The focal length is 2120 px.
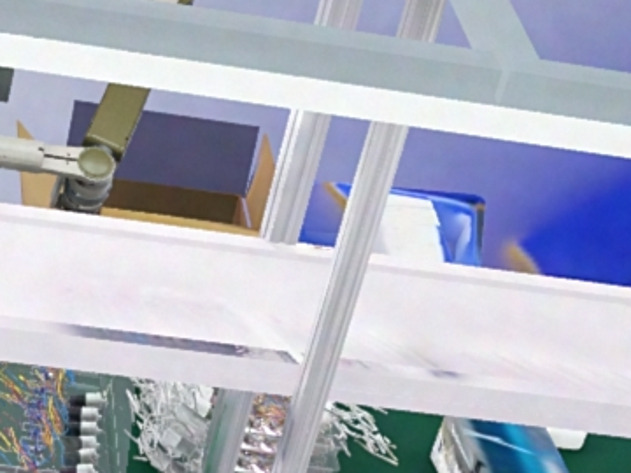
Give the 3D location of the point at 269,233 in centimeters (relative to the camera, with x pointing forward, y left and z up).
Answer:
(306.3, 6.7, 0.4)

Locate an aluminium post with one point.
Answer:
(300,158)

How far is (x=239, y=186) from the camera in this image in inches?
173.16

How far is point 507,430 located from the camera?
3.51m

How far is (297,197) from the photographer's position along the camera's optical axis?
3.03 meters

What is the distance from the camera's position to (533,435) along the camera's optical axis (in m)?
3.52

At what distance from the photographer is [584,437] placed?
12.163 feet

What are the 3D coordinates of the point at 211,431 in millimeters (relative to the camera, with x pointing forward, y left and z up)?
(3263, 160, -301)

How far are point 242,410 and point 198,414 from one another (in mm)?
111

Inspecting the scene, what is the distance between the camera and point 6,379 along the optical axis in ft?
11.14

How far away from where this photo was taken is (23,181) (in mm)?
4034

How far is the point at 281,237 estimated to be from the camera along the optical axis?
10.042 feet
